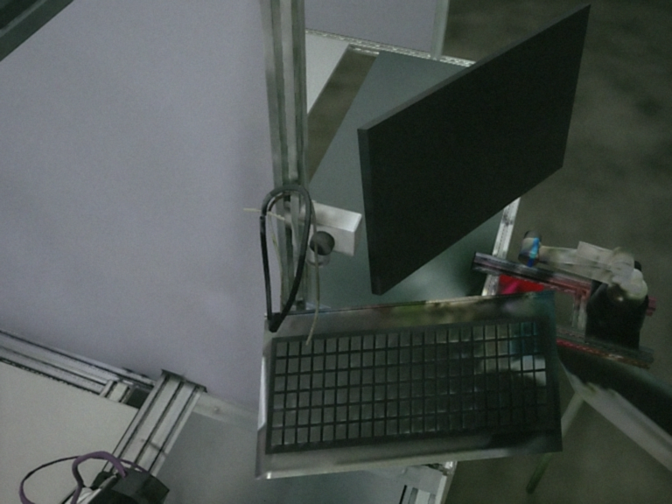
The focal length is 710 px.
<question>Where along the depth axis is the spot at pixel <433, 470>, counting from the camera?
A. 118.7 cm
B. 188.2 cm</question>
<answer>A. 118.7 cm</answer>
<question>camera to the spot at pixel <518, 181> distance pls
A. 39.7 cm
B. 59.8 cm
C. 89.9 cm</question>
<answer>C. 89.9 cm</answer>
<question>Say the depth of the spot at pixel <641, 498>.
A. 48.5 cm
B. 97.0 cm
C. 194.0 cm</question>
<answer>C. 194.0 cm</answer>
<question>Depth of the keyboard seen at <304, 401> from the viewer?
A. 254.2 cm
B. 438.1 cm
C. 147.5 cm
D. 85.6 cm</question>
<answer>D. 85.6 cm</answer>
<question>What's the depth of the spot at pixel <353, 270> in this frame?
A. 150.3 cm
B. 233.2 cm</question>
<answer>A. 150.3 cm</answer>
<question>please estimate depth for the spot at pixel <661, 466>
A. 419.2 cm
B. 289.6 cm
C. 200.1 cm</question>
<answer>C. 200.1 cm</answer>
